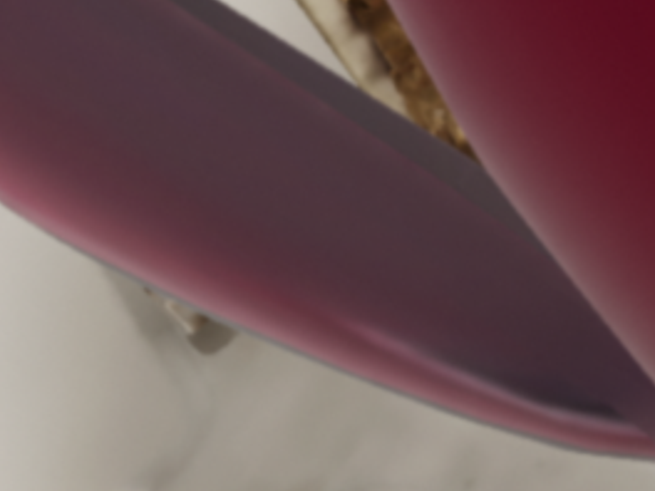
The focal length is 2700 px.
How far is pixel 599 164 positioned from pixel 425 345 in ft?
0.268

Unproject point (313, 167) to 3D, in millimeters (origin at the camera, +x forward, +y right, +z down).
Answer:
(241, -1, -7)

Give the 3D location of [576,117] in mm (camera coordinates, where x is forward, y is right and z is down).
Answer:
(171, 16, -8)

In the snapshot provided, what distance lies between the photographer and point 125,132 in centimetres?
24.6

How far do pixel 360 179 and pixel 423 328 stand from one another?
0.054 feet

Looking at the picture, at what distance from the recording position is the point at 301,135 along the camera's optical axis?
0.242 meters

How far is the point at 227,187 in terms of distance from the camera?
9.62 inches

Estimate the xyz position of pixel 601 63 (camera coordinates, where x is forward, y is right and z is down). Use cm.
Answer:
(16.4, 1.7, -1.1)

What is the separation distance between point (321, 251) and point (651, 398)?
0.035 m

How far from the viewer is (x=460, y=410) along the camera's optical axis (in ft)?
0.900

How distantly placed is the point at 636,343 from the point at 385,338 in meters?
0.058

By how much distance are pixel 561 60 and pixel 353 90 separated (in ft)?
0.284

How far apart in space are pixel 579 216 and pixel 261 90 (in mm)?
66

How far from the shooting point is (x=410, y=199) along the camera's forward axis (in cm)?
24.4

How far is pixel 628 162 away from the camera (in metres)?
0.169

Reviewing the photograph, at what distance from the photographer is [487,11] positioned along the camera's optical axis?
0.174 metres

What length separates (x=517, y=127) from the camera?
0.598ft

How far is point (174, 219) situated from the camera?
0.253 m
